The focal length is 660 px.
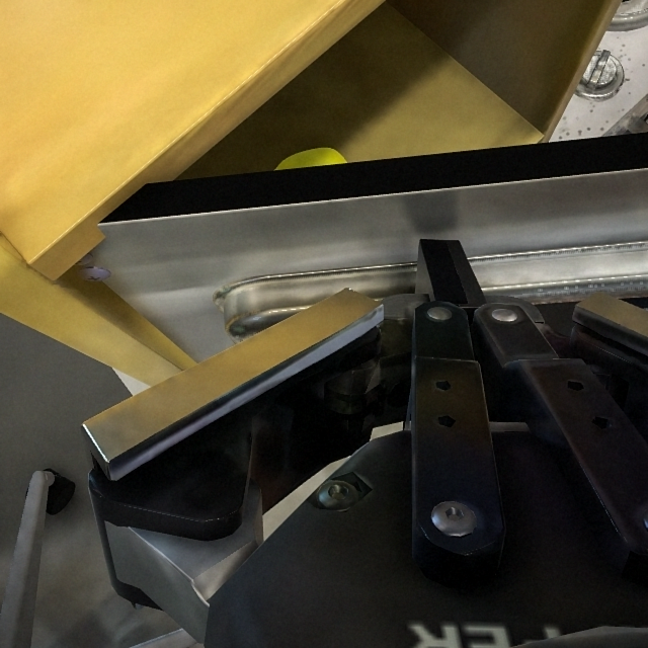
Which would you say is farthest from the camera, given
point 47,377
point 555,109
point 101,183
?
point 47,377

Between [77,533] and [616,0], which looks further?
[77,533]

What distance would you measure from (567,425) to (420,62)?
0.40 m

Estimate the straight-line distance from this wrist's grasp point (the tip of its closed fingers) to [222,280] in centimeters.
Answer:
6.0

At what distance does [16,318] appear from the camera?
0.15m

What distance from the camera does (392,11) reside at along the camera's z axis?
1.475 feet

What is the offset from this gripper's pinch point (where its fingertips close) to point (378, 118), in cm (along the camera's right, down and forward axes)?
(0.6, -12.0, 25.8)

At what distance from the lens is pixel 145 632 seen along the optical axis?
105.8cm

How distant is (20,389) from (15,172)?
1.14m

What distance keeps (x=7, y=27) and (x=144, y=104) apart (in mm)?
41

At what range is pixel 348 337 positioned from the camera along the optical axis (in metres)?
0.12

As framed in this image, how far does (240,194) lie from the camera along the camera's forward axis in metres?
0.15

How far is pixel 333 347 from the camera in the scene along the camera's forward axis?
0.372 feet

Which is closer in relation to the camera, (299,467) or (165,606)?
(165,606)

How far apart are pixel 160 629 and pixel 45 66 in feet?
3.54

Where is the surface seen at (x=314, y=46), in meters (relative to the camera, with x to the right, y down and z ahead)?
(-0.002, -0.066, 0.156)

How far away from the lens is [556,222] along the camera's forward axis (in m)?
0.17

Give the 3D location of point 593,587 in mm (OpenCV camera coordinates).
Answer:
(31, 30, 76)

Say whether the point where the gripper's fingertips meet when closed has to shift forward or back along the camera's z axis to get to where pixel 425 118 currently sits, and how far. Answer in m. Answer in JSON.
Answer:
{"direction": "forward", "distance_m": 0.256}

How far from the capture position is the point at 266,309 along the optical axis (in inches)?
7.28

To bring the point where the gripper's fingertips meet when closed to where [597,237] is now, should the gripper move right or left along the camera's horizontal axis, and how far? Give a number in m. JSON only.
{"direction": "right", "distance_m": 0.045}

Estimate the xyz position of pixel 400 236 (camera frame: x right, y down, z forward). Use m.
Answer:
(0.019, -0.022, 0.166)

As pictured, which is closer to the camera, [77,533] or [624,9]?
[624,9]

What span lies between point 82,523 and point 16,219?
108.3 cm

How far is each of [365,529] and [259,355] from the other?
0.04 meters

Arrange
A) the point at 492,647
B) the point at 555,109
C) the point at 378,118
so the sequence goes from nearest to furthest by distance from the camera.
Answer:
the point at 492,647
the point at 555,109
the point at 378,118

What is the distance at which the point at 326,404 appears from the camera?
127mm
